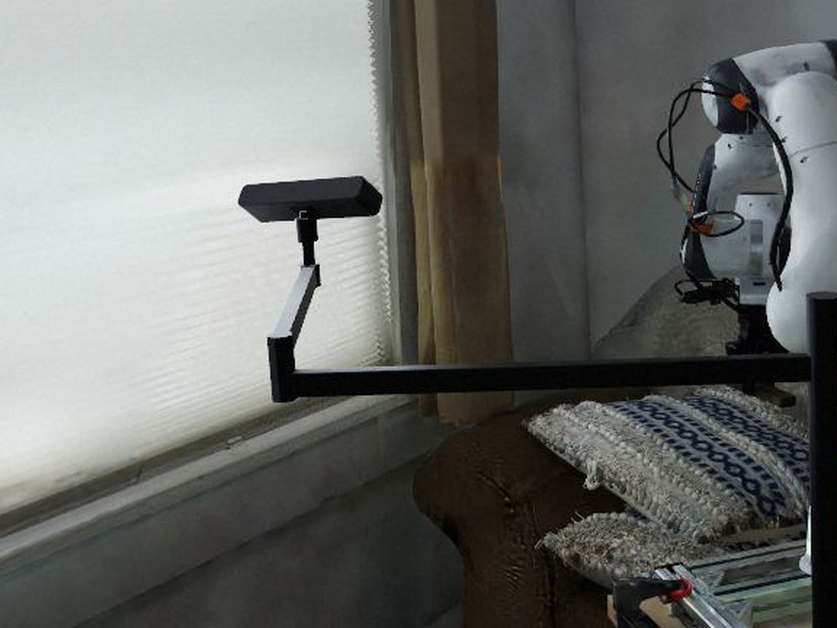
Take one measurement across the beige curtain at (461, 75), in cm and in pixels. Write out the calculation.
Physical span: about 18.3 cm
Endpoints: (401, 79), (498, 73)
Span in pixels = sqrt((498 - 401)^2 + (79 - 73)^2) = 97 px
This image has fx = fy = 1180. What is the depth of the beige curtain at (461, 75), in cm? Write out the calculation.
Depth = focal length * physical span / span in pixels = 1180 * 18.3 / 97 = 222.6 cm
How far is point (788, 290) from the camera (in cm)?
140.2
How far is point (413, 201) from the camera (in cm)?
224.9
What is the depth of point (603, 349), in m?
2.611
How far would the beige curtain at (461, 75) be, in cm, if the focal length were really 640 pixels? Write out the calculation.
Depth = focal length * physical span / span in pixels = 640 * 18.3 / 97 = 120.7 cm
